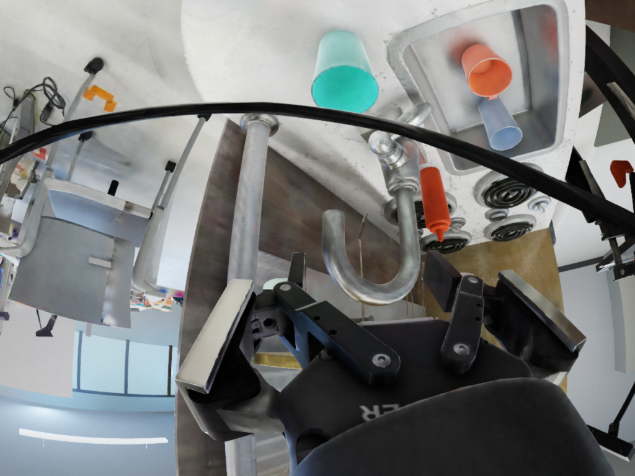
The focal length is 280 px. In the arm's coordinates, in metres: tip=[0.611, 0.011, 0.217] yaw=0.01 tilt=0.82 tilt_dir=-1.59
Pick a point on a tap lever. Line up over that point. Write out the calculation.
Tap lever: pixel (379, 142)
Going straight down, the gripper lands at: (352, 80)
Offset right in the picture ~ 0.027 m
Offset up in the picture ~ -0.033 m
Picture right, in the arm's axes = (cos(yaw), sin(yaw)) = (cos(0.01), sin(0.01)) = (1.000, 0.010)
Picture up, in the arm's axes = (-sin(yaw), cos(yaw)) = (-0.010, 1.000)
Move = offset right * picture right + offset up * picture up = 0.027 * (1.000, 0.010) + (-0.033) * (-0.010, 1.000) = (0.027, -0.033) m
New position = tip + move = (0.611, 0.011) + (0.027, -0.033) = (0.638, -0.022) m
Length of the move = sqrt(0.027**2 + (-0.033)**2) = 0.043 m
Lined up before the move (within 0.02 m)? 0.043 >= 0.02, so no
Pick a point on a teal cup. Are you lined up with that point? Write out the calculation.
Teal cup: pixel (346, 77)
Going straight down, the gripper lands at: (352, 80)
Offset right in the picture ~ -0.007 m
Offset up in the picture ~ 0.020 m
Picture right, in the arm's axes = (cos(yaw), sin(yaw)) = (cos(0.01), sin(0.01)) = (1.000, 0.010)
Picture up, in the arm's axes = (-sin(yaw), cos(yaw)) = (-0.010, 1.000)
Move = offset right * picture right + offset up * picture up = -0.007 * (1.000, 0.010) + 0.020 * (-0.010, 1.000) = (-0.007, 0.020) m
New position = tip + move = (0.611, 0.011) + (-0.007, 0.020) = (0.604, 0.031) m
Length of the move = sqrt((-0.007)**2 + 0.020**2) = 0.021 m
Lined up (within 0.02 m)? 0.021 >= 0.02, so no
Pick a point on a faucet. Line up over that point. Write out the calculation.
Faucet: pixel (333, 245)
Going straight down, the gripper lands at: (352, 80)
Offset right in the picture ~ -0.017 m
Offset up in the picture ~ -0.042 m
Picture right, in the arm's axes = (cos(yaw), sin(yaw)) = (cos(0.01), sin(0.01)) = (1.000, 0.010)
Picture up, in the arm's axes = (-sin(yaw), cos(yaw)) = (-0.010, 1.000)
Move = offset right * picture right + offset up * picture up = -0.017 * (1.000, 0.010) + (-0.042) * (-0.010, 1.000) = (-0.017, -0.042) m
New position = tip + move = (0.611, 0.011) + (-0.017, -0.042) = (0.594, -0.031) m
Length of the move = sqrt((-0.017)**2 + (-0.042)**2) = 0.045 m
Lined up before the move (within 0.02 m)? 0.045 >= 0.02, so no
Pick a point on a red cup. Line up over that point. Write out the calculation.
Red cup: pixel (484, 72)
Going straight down, the gripper lands at: (352, 80)
Offset right in the picture ~ 0.172 m
Offset up in the picture ~ -0.002 m
Picture right, in the arm's axes = (cos(yaw), sin(yaw)) = (cos(0.01), sin(0.01)) = (1.000, 0.010)
Picture up, in the arm's axes = (-sin(yaw), cos(yaw)) = (-0.010, 1.000)
Move = offset right * picture right + offset up * picture up = 0.172 * (1.000, 0.010) + (-0.002) * (-0.010, 1.000) = (0.172, 0.000) m
New position = tip + move = (0.611, 0.011) + (0.172, 0.000) = (0.783, 0.011) m
Length of the move = sqrt(0.172**2 + 0.000**2) = 0.172 m
Lined up before the move (within 0.02 m)? 0.172 >= 0.02, so no
